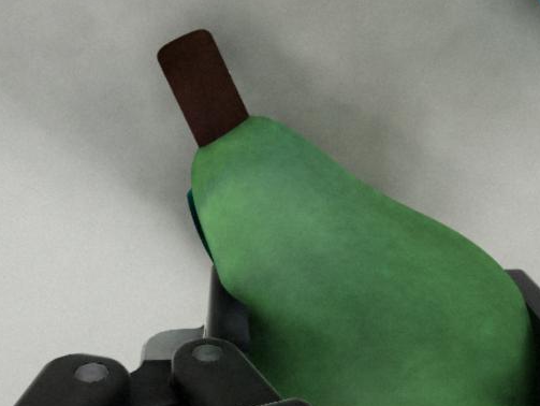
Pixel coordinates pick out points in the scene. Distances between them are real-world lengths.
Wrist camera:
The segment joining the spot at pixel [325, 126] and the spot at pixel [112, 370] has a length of 3.6 inches.
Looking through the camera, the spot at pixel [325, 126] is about 7.3 inches away.
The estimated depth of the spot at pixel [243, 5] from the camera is 6.7 inches.
